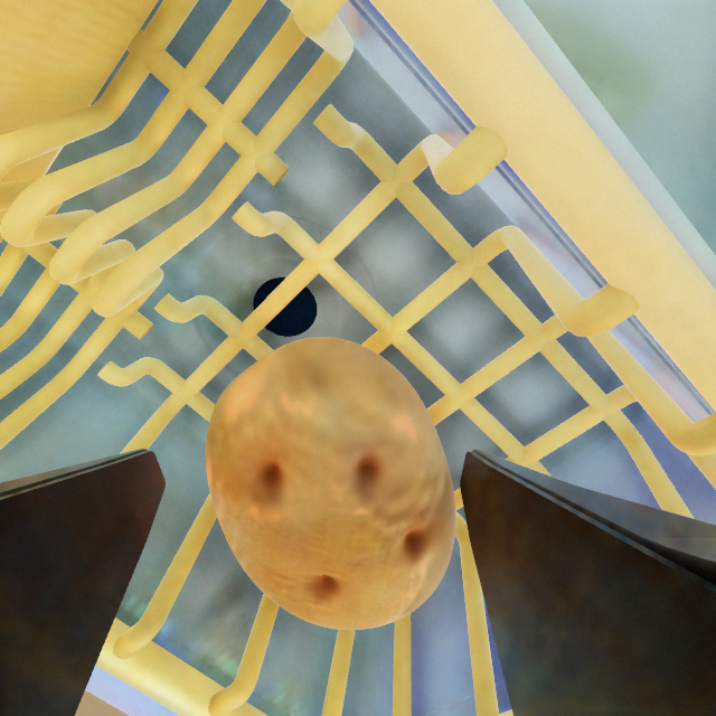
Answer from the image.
Question: Which is closer to where the photo was taken from, the yellow dish rack at pixel 680,317 or the brown potato at pixel 368,505?
Answer: The yellow dish rack.

Question: Work out which of the spot at pixel 525,505 and the spot at pixel 39,465 is closer to the camera.
Answer: The spot at pixel 525,505.

Question: depth from camera for the spot at pixel 267,338
Answer: 138 mm.

Question: Quick one: depth of the spot at pixel 195,302?
Answer: 118 mm.

Question: What's the distance to the spot at pixel 570,16 from the camera position?
Answer: 101 mm.

Question: What's the camera depth reading for the spot at pixel 528,519?
Answer: 70 mm.

